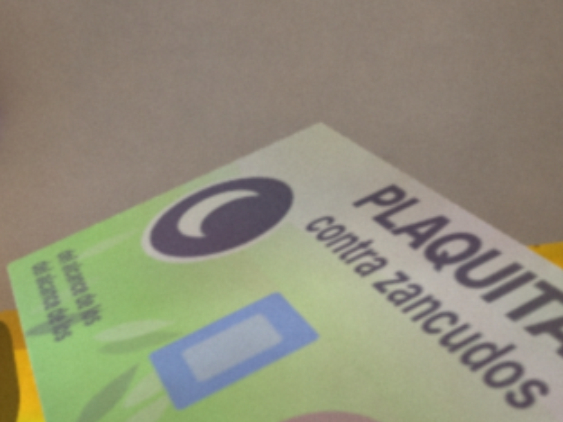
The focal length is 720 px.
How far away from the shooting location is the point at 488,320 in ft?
0.362

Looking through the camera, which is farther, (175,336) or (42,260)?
(42,260)

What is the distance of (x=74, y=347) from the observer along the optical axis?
5.34 inches

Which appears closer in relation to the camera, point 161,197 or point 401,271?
point 401,271

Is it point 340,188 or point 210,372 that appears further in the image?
point 340,188

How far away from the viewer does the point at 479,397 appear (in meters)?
0.097

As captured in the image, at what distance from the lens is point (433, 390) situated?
0.100 metres

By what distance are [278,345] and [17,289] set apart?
0.073 meters

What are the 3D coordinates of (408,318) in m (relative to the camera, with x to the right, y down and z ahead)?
(0.021, 0.017, 0.116)

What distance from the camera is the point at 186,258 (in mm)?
153

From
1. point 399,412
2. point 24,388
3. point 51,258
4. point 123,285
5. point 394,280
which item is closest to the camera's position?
point 399,412

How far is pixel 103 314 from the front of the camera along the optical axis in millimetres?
143

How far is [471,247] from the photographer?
0.128 metres

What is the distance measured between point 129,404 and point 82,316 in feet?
0.111

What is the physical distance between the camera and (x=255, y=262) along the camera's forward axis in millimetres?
143

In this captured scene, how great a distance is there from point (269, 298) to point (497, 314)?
0.041 meters

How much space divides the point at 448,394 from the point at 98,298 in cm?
7.8

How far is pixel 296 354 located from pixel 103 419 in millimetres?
31

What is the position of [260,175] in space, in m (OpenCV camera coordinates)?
(-0.005, -0.009, 0.177)

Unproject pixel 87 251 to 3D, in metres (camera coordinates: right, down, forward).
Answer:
(-0.044, 0.009, 0.170)

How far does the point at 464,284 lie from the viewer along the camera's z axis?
4.70 inches

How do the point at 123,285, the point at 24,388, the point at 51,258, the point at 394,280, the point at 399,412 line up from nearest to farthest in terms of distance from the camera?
the point at 399,412
the point at 394,280
the point at 123,285
the point at 51,258
the point at 24,388

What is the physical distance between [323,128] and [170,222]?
0.049 m
